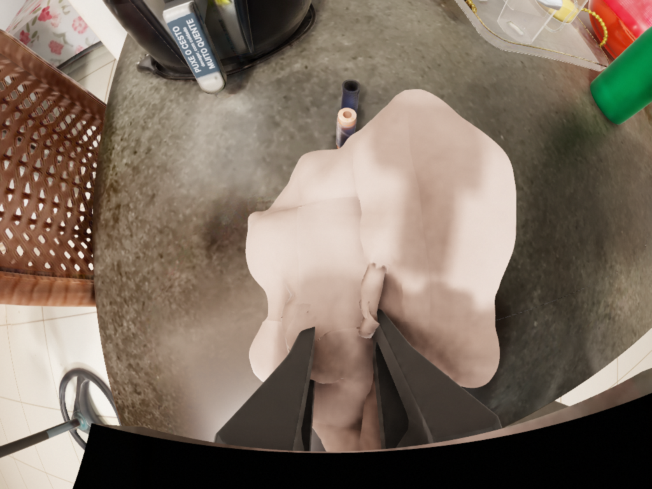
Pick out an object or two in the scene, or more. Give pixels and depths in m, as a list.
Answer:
- small clear container (535, 14): 0.265 m
- brown wicker chair (61, 281): 0.230 m

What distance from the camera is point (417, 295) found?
4.38 inches

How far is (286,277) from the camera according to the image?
0.125m

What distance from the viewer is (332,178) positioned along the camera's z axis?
0.136m

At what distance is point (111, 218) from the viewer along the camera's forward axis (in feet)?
0.947

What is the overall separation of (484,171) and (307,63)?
12.25 inches

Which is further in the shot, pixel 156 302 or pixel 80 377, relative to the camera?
pixel 80 377

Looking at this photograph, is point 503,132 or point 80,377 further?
point 80,377

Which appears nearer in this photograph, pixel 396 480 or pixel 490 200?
pixel 396 480

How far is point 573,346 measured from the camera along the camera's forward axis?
0.839 feet

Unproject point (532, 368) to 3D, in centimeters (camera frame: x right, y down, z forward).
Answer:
(23.2, 14.0, 25.4)

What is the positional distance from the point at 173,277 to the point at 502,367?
0.359m

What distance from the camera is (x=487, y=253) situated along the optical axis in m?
0.099

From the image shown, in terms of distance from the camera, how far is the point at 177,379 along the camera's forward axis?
0.257 metres

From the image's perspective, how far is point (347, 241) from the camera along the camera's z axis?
0.427ft

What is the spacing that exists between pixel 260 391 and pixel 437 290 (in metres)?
0.075

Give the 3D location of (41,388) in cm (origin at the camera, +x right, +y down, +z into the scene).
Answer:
(-151.5, 76.5, 90.5)

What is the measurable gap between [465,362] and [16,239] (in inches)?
15.37
